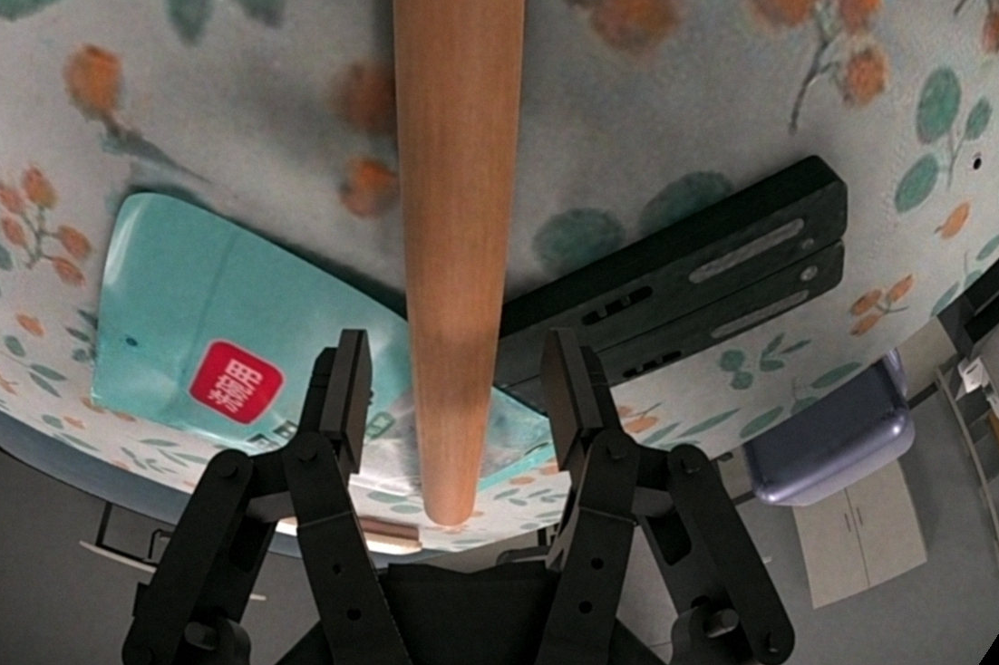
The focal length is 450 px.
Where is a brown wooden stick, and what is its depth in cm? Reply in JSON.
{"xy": [460, 21], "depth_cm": 6.9}
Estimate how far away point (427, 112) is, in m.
0.08
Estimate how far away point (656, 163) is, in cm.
11.9
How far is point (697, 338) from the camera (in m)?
0.16
